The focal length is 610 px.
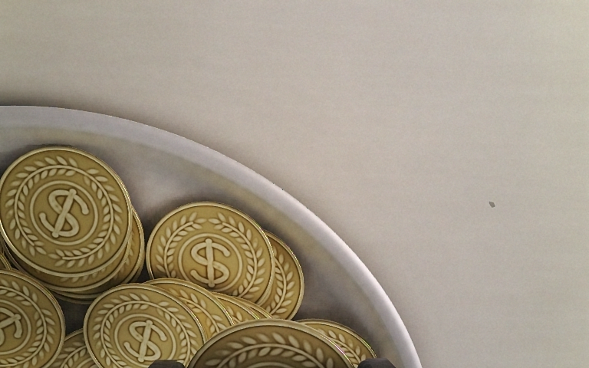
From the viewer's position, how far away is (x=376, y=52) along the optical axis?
148 mm

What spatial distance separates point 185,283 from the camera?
15.5 centimetres

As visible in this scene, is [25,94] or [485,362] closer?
[25,94]

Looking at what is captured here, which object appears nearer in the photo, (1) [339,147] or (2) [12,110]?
(2) [12,110]

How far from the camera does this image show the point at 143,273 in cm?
16.7

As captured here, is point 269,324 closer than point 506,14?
Yes

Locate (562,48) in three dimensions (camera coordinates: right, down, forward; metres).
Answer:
(0.065, -0.033, 0.147)

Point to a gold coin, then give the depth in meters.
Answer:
[211, 313], 0.158 meters

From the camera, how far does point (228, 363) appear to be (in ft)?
0.372

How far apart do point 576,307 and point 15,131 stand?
0.153m

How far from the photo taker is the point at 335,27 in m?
0.146

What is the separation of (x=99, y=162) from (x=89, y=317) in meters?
0.043

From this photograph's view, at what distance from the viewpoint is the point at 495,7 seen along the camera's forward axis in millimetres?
144

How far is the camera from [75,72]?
0.496 feet

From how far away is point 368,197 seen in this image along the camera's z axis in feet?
0.527

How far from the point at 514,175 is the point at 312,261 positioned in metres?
0.057

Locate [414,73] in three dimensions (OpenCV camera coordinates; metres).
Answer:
(0.029, -0.027, 0.150)

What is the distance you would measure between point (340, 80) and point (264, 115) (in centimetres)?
2.1
